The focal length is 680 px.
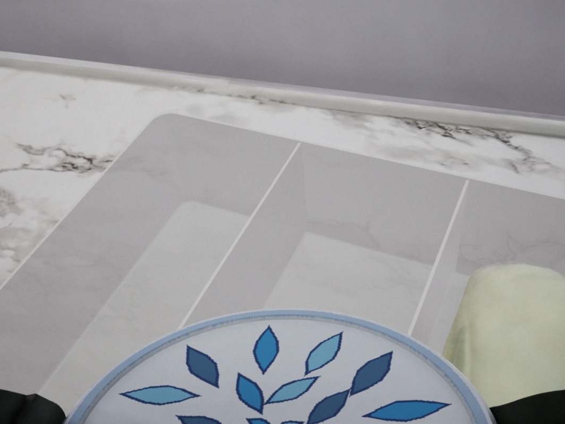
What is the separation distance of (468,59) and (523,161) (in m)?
0.065

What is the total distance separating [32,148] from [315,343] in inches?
12.89

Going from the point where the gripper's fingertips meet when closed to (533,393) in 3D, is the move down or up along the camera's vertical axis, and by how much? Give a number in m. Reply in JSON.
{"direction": "down", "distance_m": 0.032}

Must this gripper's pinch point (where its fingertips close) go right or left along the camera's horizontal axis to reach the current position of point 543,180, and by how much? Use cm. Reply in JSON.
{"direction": "right", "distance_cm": 13.3}

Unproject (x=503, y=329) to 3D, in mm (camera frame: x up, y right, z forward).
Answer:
(-42, 78, 241)

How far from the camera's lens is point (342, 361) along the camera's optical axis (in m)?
0.110

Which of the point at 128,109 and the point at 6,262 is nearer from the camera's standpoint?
the point at 6,262

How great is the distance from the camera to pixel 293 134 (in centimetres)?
38.5

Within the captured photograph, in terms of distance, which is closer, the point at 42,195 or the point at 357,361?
the point at 357,361

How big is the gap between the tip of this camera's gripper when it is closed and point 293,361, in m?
0.007

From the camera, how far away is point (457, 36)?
0.365m

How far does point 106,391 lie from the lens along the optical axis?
0.349 feet

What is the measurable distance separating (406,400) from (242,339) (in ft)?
0.100

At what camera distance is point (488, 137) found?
369 millimetres

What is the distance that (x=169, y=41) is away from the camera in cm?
43.0

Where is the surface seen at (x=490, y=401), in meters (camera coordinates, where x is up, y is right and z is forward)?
(-0.062, 0.068, 0.222)

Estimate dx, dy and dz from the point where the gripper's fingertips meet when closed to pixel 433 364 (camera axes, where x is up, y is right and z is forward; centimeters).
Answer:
(0.4, 2.5, 0.1)

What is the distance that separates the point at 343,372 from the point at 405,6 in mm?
294

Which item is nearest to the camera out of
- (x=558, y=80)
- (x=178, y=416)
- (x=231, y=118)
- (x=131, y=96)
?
(x=178, y=416)

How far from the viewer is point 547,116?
0.380 metres

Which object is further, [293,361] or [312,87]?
[312,87]

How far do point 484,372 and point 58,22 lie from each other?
35.7 cm

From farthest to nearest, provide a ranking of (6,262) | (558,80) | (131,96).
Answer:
1. (131,96)
2. (558,80)
3. (6,262)

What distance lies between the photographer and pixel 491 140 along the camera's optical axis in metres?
0.367

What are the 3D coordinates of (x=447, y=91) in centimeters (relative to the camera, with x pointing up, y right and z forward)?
(6.9, 9.5, 39.2)

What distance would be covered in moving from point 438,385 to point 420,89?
1.030ft

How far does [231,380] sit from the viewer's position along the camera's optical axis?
10.7 cm
